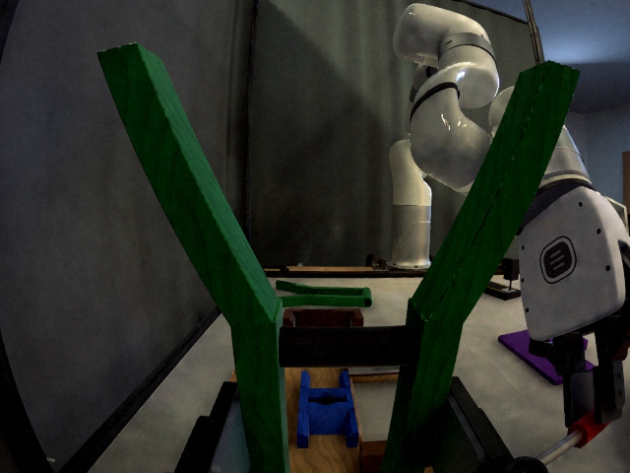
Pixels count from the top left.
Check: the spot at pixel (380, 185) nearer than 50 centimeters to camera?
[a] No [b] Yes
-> a
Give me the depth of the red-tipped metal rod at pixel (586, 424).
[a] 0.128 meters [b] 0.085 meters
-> a
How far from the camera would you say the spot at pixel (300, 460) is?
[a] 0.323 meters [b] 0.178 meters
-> b
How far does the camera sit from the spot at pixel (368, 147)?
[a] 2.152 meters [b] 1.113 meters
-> b
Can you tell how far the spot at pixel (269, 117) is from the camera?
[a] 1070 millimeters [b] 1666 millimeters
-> a
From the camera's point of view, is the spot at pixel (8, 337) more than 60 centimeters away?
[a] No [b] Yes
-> a
